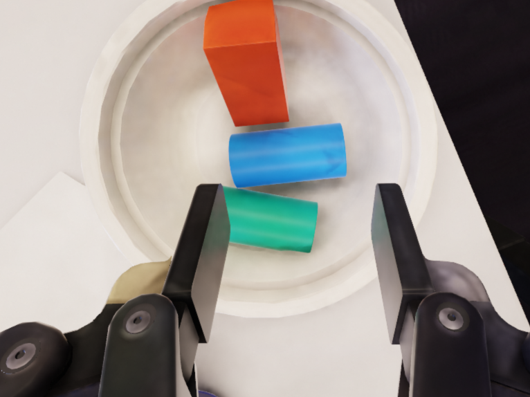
Looking at the blue cylinder at 248,158, how wide is it? Roughly is fine. -> 0.03 m
Would a 0.02 m slot accommodate the red block at 258,64 widthwise? -> No
How long is the blue cylinder at 248,158, as best you can tell? Roughly is fine. -> 0.06 m
Report the depth value at the red block at 258,64. Roughly is fine. -> 0.16 m
Roughly how long would you say the red block at 258,64 is? Roughly is fine. -> 0.06 m
